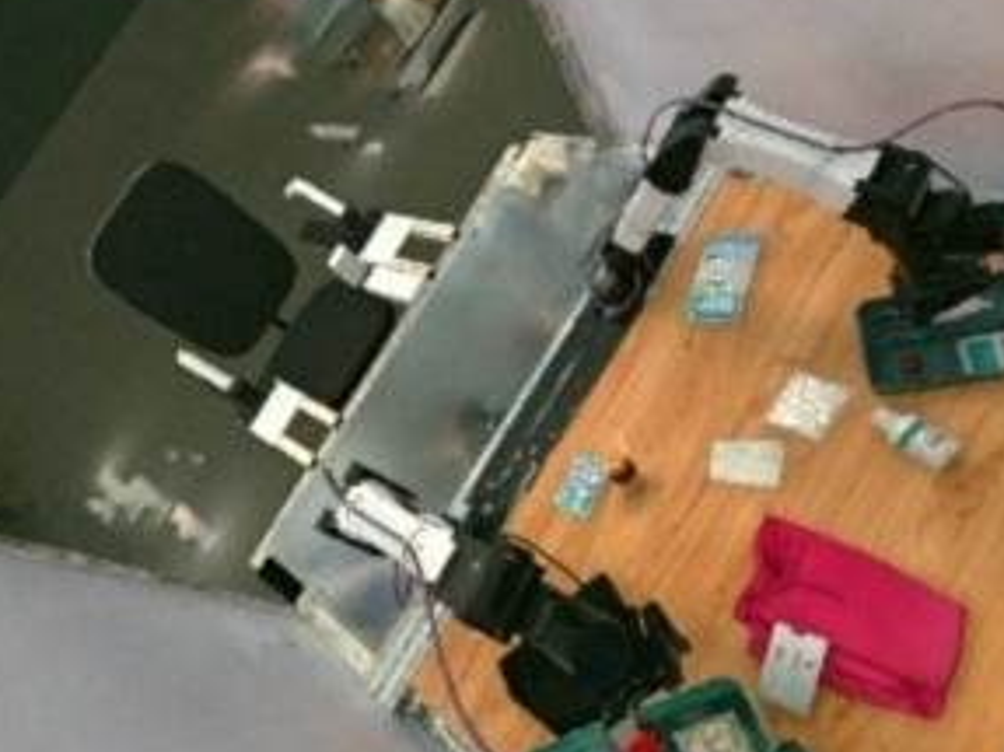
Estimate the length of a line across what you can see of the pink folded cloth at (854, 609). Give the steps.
Actual span ≈ 18.3 cm
Endpoints: (822, 688), (876, 556)
Apparent span = √((876 - 822)² + (688 - 556)²) = 143 px
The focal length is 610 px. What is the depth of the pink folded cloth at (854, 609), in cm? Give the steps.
Depth = focal length · actual span / apparent span = 610 · 18.3 / 143 = 78.1 cm
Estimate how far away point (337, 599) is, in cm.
123.9
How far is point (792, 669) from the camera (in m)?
0.786
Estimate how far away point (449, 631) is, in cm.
108.1
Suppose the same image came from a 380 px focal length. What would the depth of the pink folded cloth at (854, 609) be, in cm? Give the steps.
Depth = focal length · actual span / apparent span = 380 · 18.3 / 143 = 48.6 cm
